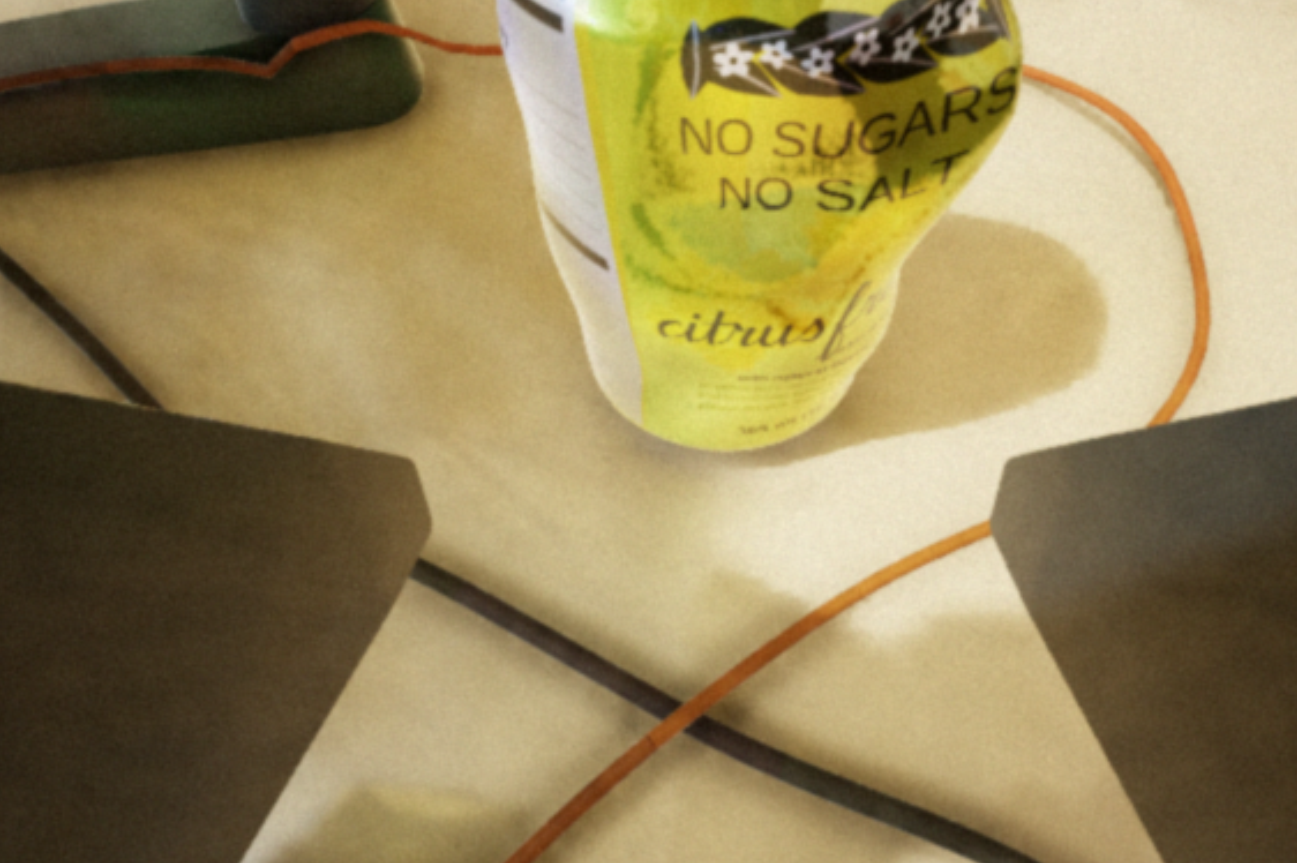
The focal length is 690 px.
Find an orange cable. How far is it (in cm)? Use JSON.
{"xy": [769, 649], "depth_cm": 13.3}
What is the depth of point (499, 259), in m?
0.197
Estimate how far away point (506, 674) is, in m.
0.139
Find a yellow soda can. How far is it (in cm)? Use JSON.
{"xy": [811, 132], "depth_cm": 8.8}
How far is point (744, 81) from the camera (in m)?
0.081
